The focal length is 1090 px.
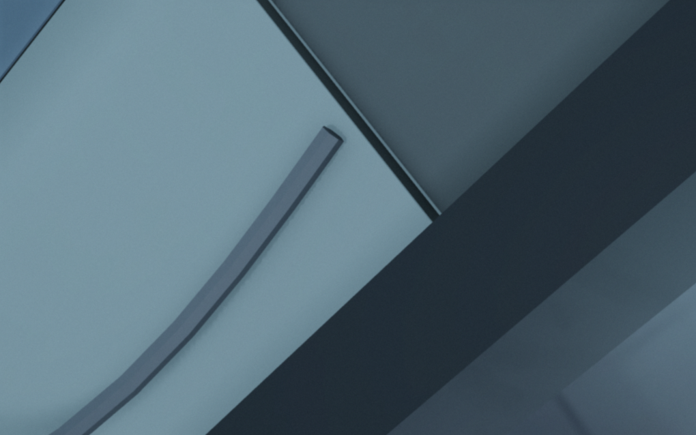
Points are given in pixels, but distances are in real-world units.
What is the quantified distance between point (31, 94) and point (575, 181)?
0.27 meters

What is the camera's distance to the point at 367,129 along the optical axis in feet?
1.04

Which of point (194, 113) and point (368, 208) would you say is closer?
point (368, 208)

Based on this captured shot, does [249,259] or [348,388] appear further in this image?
[249,259]

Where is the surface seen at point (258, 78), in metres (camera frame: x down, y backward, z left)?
(-0.042, -0.325, 0.027)

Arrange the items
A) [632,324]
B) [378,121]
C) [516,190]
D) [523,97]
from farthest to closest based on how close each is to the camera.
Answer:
1. [378,121]
2. [523,97]
3. [632,324]
4. [516,190]

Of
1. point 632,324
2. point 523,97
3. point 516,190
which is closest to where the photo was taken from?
point 516,190

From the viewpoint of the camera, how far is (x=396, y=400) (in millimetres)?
152

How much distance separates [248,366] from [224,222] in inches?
1.74

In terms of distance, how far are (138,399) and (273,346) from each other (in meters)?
0.06

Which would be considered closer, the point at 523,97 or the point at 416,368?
the point at 416,368

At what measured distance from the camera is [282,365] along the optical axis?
161mm

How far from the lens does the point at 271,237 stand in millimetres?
314

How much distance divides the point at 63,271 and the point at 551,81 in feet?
0.57

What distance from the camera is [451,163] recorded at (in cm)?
30.9

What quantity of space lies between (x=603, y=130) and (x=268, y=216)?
0.18 meters

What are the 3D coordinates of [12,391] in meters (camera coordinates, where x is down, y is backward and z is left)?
(0.060, -0.375, 0.116)

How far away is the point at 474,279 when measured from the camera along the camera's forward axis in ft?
0.48

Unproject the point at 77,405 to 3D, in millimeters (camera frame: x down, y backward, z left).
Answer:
(62, -361, 90)

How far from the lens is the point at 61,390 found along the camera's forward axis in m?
0.36

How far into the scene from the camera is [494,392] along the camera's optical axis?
196mm

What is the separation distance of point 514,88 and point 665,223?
0.15m

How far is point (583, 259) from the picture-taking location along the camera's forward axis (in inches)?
5.48
